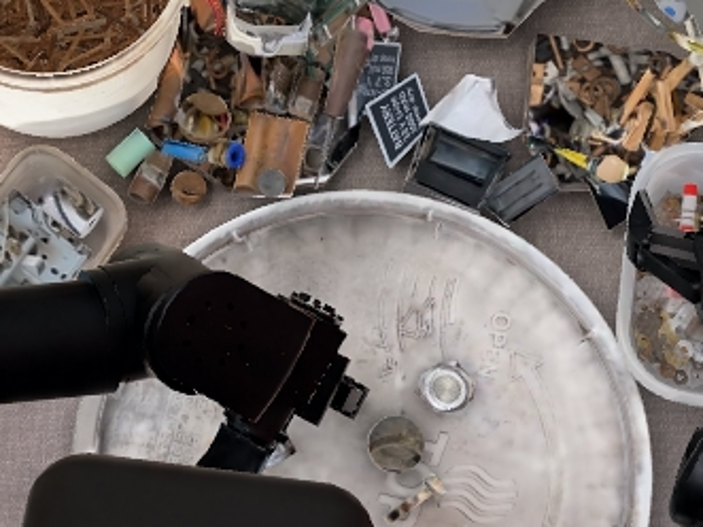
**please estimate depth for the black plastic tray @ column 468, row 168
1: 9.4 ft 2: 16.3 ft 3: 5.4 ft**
3

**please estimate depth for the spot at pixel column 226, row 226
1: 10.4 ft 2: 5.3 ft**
2

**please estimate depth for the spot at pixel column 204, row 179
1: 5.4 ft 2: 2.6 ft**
1

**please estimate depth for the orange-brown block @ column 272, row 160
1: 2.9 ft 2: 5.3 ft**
2

